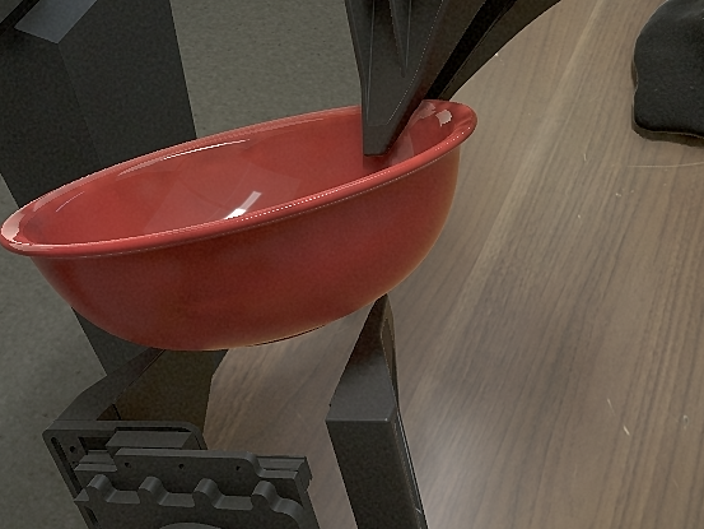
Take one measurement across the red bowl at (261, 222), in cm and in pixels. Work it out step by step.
Actual span ≈ 12.4 cm
Edges: (52, 286), (455, 185)
Apparent span = √((455 - 52)² + (286 - 185)²) = 415 px
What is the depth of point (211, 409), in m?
0.462
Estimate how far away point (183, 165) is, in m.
0.348
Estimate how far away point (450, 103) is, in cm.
29.8
